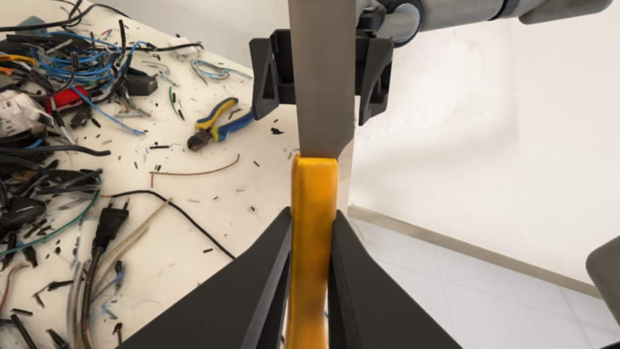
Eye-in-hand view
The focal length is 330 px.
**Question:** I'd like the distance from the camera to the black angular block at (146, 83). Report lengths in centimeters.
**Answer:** 47.8

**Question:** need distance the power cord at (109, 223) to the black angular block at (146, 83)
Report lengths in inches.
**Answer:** 9.4

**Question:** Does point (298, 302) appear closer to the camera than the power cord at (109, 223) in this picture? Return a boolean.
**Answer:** True

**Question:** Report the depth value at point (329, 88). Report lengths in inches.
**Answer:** 3.4

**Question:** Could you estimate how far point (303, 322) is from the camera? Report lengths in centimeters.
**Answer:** 11.9

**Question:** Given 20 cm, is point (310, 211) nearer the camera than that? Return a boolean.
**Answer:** True

